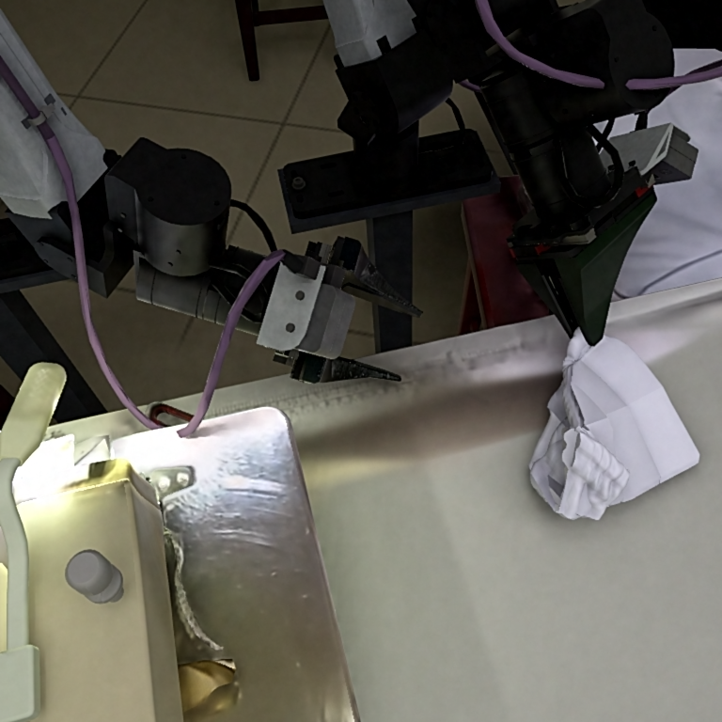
### please estimate depth for the dark stool at [248, 22]
[A] 1868 millimeters
[B] 923 millimeters
[A] 1868 millimeters

### Quick check: how far is pixel [94, 404] from the white cloth at [604, 395]?
[A] 671 millimeters
[B] 1344 millimeters
[A] 671 millimeters

### What is the Euclidean distance between pixel [479, 322] and pixel [101, 565]?
[A] 505 millimeters
[B] 1093 millimeters
[B] 1093 millimeters

### Give me the depth of pixel [306, 343].
[A] 110 millimeters
[B] 218 millimeters
[C] 860 millimeters
[D] 433 millimeters
[D] 433 millimeters

### Find the depth of the white cloth at [604, 395].
[A] 526 millimeters
[B] 2386 millimeters
[C] 1120 millimeters
[A] 526 millimeters

### Guess how far pixel [225, 25] is from the lens.
[A] 4615 millimeters
[B] 2159 millimeters
[B] 2159 millimeters

### how far is the dark stool at [248, 22] from pixel [306, 343] in real life
[A] 444 millimeters
[B] 867 millimeters
[C] 228 millimeters
[D] 1690 millimeters
[D] 1690 millimeters

